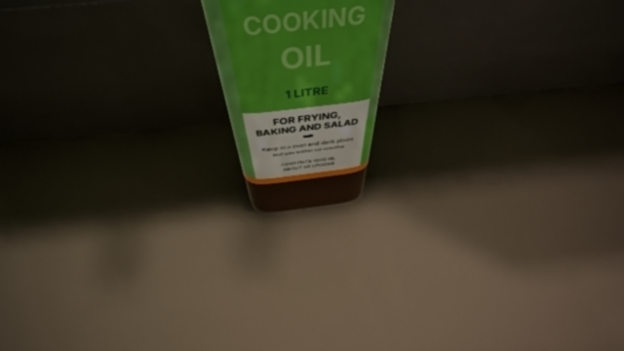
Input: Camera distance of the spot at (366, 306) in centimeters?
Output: about 22.7 cm
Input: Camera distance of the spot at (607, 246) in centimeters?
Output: about 24.7 cm
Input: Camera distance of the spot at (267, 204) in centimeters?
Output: about 24.8 cm
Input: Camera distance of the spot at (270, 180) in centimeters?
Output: about 22.8 cm
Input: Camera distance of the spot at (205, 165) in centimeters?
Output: about 28.5 cm
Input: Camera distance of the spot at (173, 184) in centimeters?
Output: about 27.6 cm
